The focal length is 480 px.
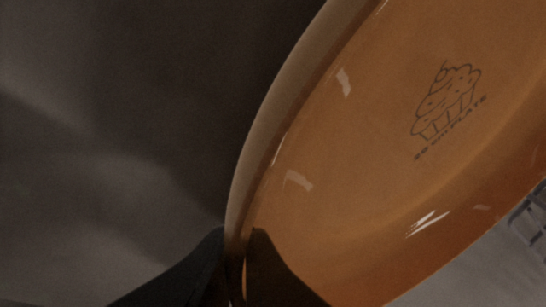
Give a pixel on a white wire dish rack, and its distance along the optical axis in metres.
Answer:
(527, 203), 0.281 metres

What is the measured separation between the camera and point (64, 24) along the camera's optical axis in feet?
0.36

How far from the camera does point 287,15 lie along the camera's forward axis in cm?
14.1

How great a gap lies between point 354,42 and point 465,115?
120 millimetres

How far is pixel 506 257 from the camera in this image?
419mm

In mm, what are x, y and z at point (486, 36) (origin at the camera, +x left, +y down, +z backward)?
(-70, -38, -156)

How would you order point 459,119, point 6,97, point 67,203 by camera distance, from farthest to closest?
point 459,119 > point 67,203 > point 6,97

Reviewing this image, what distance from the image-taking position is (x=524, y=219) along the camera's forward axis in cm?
38.2

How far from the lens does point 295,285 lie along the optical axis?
3.68 inches

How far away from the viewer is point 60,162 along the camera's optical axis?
129mm

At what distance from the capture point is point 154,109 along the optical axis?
0.443ft

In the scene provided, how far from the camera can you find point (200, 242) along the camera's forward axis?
0.12 metres

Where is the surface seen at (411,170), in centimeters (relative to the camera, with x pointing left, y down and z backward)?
(-5.6, 0.7, -19.3)

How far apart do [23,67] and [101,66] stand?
0.058 ft

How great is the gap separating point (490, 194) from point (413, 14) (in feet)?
0.49

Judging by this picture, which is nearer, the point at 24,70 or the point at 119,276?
the point at 24,70

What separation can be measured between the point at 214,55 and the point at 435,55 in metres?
0.07

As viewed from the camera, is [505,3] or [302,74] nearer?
[302,74]
